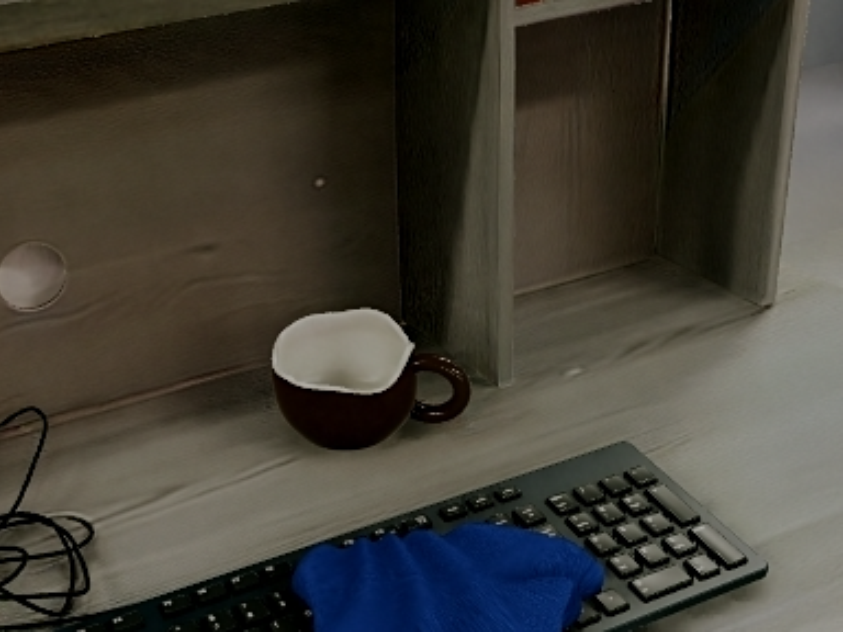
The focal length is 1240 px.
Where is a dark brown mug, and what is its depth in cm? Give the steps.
Pixel: (369, 356)
Opposite edges: (276, 402), (424, 353)
Size in pixels = sqrt((424 - 276)^2 + (402 - 353)^2) = 156 px
Actual size ≈ 10.7 cm
Depth = focal length * actual size / size in pixels = 1240 * 10.7 / 156 = 85.1 cm
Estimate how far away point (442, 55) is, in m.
0.883
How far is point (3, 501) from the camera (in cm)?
83.5
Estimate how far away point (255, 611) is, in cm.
67.0
